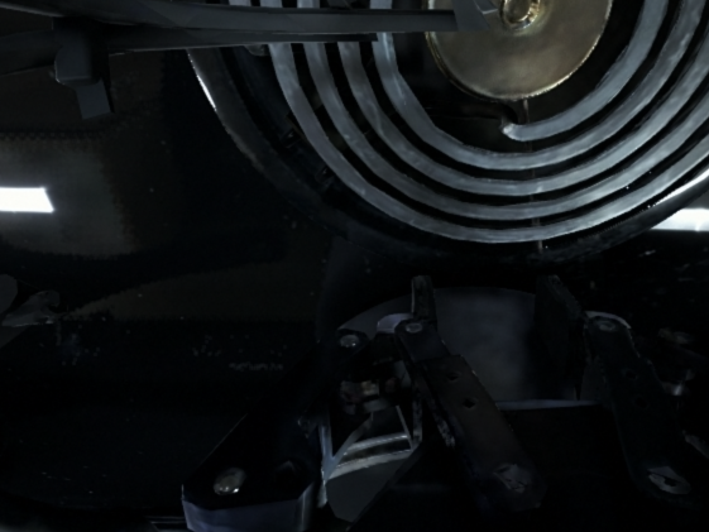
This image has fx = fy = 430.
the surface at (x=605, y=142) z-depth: 18.6 cm.
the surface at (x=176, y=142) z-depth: 18.9 cm.
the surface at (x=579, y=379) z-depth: 12.5 cm.
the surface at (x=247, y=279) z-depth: 23.1 cm.
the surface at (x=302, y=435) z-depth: 8.9 cm.
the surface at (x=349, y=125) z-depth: 16.2 cm.
